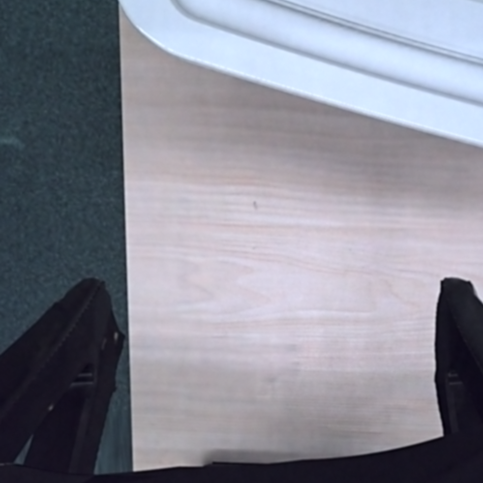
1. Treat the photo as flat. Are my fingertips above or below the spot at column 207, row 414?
In the photo, the fingertips are above the spot at column 207, row 414.
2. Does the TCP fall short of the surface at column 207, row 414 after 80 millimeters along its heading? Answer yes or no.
Yes.
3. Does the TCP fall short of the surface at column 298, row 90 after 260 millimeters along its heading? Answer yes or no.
No.
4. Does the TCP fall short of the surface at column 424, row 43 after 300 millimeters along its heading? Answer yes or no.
No.
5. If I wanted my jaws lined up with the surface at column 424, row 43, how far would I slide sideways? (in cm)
Something like 5.4 centimeters to the right.
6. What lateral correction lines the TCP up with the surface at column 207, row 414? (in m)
From here, 0.072 meters to the left.
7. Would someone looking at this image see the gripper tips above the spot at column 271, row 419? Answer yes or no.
Yes.
